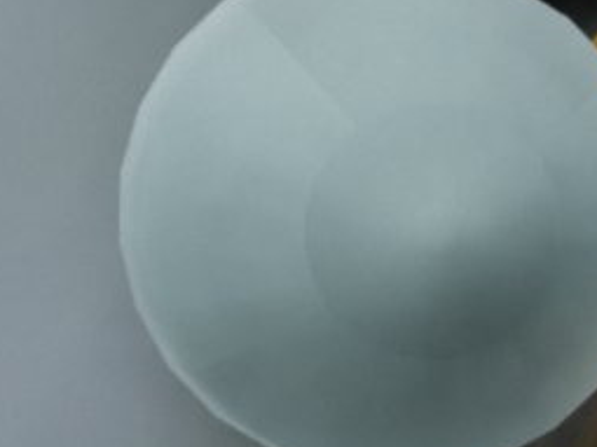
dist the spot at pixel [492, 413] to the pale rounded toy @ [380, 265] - 1.4cm.
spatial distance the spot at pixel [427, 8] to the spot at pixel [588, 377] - 2.3cm.
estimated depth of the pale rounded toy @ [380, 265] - 5.4cm.
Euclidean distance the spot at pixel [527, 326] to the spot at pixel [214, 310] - 1.7cm.
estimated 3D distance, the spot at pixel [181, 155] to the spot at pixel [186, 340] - 1.1cm.
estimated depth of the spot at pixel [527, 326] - 5.6cm.
